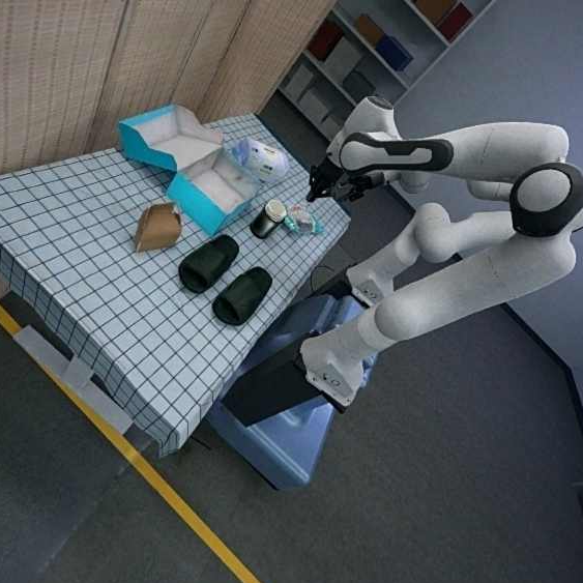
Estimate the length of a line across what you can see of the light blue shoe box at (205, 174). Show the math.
True size ≈ 42.9 cm
Edges: (142, 114), (242, 210)
Size in pixels = sqrt((242 - 142)^2 + (210 - 114)^2) = 139 px
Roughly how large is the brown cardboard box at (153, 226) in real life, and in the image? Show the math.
True size ≈ 11.6 cm
Edges: (136, 229), (181, 223)
Size in pixels = sqrt((181 - 136)^2 + (229 - 223)^2) = 45 px
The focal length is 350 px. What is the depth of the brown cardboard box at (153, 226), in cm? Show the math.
Depth = focal length * true size / size in pixels = 350 * 11.6 / 45 = 90.2 cm
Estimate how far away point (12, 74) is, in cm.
70.3
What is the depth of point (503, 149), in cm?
65.3
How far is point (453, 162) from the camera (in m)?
0.712
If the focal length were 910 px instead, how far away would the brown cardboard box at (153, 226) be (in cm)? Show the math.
Depth = focal length * true size / size in pixels = 910 * 11.6 / 45 = 234.6 cm
